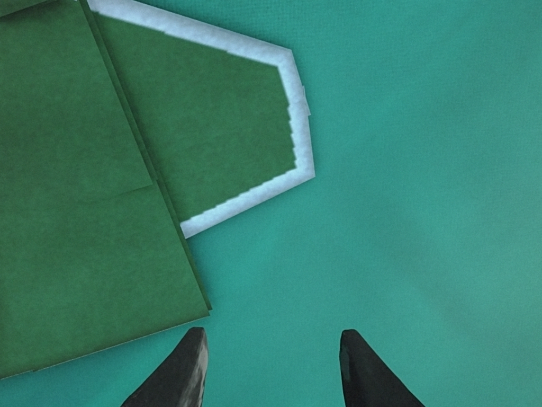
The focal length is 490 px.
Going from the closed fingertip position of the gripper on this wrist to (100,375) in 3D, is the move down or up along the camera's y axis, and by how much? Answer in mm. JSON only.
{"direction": "down", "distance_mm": 51}

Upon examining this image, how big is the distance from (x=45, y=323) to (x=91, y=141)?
0.086 metres

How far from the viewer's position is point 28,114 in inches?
7.42

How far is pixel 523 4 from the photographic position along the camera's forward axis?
0.682ft

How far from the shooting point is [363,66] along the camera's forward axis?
210 mm

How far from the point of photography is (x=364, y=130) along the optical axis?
21.8 cm

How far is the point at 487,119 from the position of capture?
0.724 feet

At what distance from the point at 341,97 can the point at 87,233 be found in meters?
0.123

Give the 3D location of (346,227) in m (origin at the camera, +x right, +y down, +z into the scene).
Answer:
(0.035, 0.011, 0.230)

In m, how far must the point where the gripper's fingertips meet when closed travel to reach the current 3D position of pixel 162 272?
0.102

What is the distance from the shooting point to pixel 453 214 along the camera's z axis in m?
0.232

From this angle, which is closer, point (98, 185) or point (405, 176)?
point (98, 185)

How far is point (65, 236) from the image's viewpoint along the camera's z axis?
0.682 ft

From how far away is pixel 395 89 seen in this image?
8.42 inches

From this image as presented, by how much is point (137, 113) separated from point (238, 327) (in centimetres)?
11.1

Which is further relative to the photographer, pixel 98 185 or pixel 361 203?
pixel 361 203

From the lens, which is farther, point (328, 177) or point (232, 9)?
point (328, 177)

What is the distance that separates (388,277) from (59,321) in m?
0.153

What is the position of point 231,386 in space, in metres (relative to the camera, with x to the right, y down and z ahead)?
(-0.020, 0.092, 0.250)

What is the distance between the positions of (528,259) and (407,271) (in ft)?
0.198

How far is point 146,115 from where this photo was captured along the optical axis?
0.203m

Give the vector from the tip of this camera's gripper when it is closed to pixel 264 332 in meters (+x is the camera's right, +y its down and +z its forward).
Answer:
(-0.004, 0.030, 0.117)

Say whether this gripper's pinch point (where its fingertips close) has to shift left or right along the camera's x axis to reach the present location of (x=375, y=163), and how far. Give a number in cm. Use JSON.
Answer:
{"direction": "right", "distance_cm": 4.6}

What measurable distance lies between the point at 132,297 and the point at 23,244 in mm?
51

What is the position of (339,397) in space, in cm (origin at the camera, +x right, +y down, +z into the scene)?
(3.6, 10.0, 25.6)
